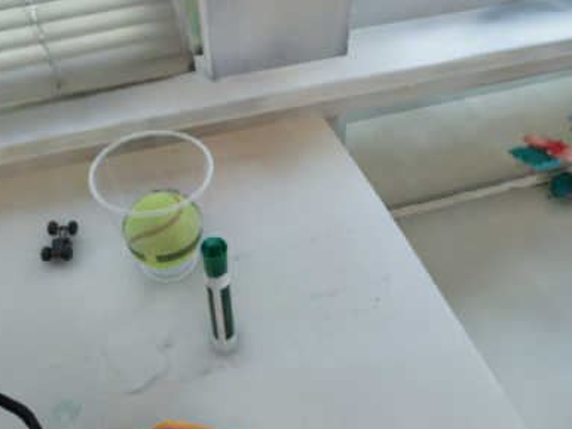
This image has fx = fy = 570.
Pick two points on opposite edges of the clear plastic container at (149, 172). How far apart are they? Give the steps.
Actual size ≈ 8.8 cm
Edges: (118, 229), (213, 166)
Apparent size = √((213 - 118)² + (229 - 166)²) = 114 px
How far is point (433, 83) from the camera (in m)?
0.69
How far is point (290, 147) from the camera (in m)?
0.62
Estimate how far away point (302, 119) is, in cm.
66.1
